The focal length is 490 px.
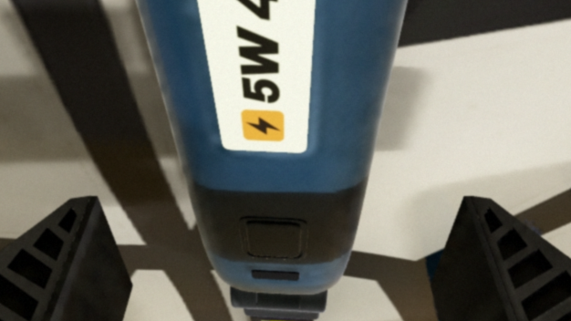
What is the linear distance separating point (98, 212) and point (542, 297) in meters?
0.07

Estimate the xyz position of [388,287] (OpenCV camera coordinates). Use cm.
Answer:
(4.1, 5.1, 19.5)

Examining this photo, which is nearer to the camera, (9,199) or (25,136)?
(25,136)

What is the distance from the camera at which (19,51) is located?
10.9 cm

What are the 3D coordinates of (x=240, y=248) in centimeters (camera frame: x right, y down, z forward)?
(-1.0, 1.9, 10.2)

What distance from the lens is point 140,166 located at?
0.454 feet

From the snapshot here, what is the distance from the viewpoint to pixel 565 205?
0.501 feet

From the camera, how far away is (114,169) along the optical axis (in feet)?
0.46

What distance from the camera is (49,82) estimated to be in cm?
11.5

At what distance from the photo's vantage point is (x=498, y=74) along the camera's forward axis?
0.373ft

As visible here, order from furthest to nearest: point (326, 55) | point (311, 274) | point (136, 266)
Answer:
point (136, 266)
point (311, 274)
point (326, 55)

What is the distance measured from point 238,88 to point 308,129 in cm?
1.2

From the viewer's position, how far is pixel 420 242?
16.9 cm

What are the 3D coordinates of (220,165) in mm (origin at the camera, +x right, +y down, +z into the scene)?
(-11, 1, 78)

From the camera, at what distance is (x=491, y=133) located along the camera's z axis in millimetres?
128

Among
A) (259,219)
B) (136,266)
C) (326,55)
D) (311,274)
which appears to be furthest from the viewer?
(136,266)

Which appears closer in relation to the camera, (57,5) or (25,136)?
(57,5)

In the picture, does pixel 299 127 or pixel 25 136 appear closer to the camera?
pixel 299 127

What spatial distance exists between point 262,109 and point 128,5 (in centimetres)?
5.1

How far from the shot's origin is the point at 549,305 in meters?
0.07

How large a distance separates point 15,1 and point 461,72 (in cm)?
9.7

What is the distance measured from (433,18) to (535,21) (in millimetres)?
22

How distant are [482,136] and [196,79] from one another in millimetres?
91
